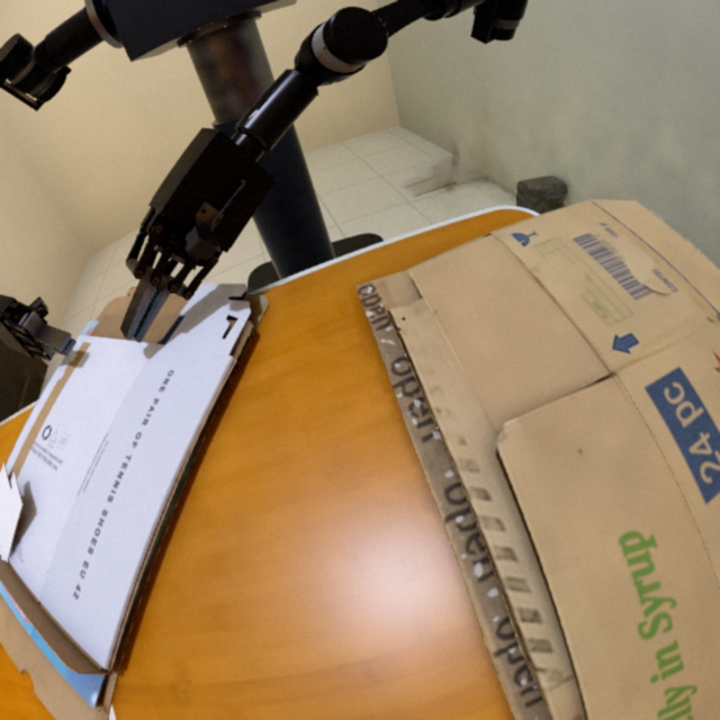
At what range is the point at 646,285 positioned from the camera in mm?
233

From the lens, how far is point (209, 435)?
304mm

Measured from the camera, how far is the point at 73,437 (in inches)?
12.11

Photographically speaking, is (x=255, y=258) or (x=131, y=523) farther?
(x=255, y=258)

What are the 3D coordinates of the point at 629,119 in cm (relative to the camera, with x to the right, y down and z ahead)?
(90.2, -80.4, 79.2)

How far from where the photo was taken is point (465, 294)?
0.300 meters

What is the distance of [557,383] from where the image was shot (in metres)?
0.219

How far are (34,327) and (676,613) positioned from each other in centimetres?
67.0

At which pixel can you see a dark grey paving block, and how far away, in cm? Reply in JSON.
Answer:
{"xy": [546, 185], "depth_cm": 126.8}

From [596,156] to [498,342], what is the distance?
4.413ft

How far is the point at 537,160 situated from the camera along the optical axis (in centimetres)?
137.4

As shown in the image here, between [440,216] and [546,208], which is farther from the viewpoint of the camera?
[440,216]

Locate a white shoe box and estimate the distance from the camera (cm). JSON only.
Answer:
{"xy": [119, 417], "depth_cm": 30.8}

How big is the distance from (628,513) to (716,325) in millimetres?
176

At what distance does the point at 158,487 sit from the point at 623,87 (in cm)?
151.6

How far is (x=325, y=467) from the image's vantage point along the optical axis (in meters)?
0.267

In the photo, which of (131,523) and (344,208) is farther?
(344,208)

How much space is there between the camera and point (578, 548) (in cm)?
15.4

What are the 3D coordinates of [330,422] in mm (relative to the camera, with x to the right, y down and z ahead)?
(-24, 50, 289)
